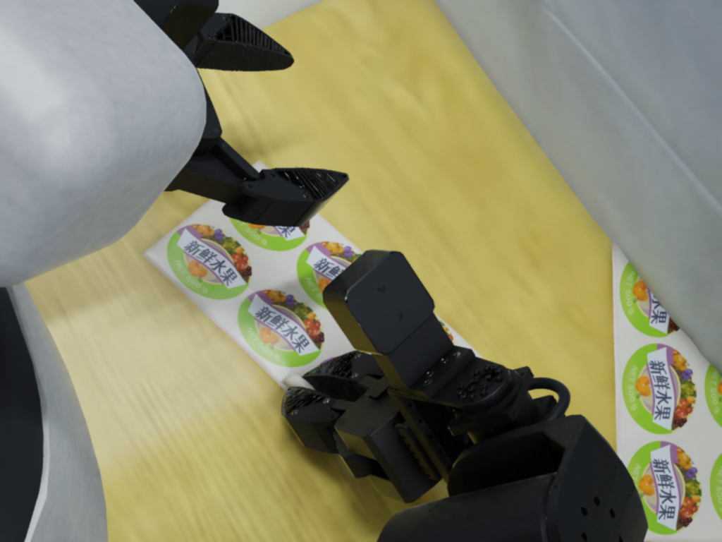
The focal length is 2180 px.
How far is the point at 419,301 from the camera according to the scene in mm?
1234

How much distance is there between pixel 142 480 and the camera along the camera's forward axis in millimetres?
1424

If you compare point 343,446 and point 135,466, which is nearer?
point 343,446

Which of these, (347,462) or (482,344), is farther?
(482,344)

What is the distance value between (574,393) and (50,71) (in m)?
0.82

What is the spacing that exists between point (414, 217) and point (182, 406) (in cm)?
21.5

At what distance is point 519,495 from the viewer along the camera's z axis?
1121mm

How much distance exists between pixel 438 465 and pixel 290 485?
17.5 cm

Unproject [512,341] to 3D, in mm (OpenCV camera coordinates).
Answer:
(103, 48, 1475)

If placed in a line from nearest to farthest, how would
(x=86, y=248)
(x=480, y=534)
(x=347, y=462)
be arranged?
(x=86, y=248) → (x=480, y=534) → (x=347, y=462)

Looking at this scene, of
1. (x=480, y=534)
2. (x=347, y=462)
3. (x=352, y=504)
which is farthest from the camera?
(x=352, y=504)

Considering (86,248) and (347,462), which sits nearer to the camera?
(86,248)

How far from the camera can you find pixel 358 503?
141.7 centimetres

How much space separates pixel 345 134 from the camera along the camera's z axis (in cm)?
155.7

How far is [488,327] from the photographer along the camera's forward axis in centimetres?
148.1

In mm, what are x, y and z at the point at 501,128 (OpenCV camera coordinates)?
(101, -102, 1560)

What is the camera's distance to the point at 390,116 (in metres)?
1.56

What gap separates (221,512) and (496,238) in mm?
277

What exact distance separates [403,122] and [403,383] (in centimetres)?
36.9

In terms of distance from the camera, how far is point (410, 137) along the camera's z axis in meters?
1.56

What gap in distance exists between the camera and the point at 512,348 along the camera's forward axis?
4.831ft

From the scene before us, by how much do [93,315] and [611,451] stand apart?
1.516 ft

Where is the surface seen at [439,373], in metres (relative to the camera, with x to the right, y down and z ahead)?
(0.044, 0.058, 1.229)
